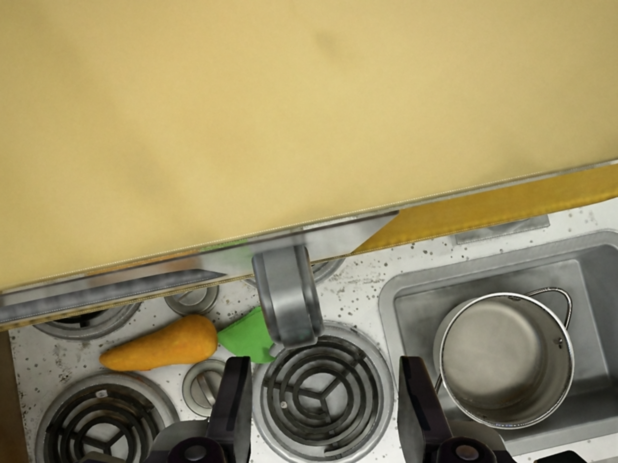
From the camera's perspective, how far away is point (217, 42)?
124 mm

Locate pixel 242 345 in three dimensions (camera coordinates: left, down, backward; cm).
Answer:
(6.2, 10.5, -51.4)

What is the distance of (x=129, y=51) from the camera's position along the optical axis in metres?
0.12

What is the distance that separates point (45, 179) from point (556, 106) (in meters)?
0.11

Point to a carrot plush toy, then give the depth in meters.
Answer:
[185, 336], 0.495 meters

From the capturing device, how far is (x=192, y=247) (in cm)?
11.9

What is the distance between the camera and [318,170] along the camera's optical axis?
0.395 ft

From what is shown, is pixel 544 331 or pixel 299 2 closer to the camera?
pixel 299 2

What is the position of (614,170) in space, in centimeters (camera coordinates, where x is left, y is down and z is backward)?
(-16.4, -3.3, -29.9)

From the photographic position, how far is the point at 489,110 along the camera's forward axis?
122 mm

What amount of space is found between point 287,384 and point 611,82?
1.422 ft

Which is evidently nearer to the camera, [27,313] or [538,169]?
[538,169]

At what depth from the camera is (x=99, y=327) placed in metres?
0.53

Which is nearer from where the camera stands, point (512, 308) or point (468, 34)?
point (468, 34)

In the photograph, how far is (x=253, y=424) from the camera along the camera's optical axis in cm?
52.4

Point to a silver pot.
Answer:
(473, 354)

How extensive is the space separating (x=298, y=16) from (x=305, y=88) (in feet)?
0.06

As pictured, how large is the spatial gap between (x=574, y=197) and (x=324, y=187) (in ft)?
0.74

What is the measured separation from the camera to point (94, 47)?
0.405 feet
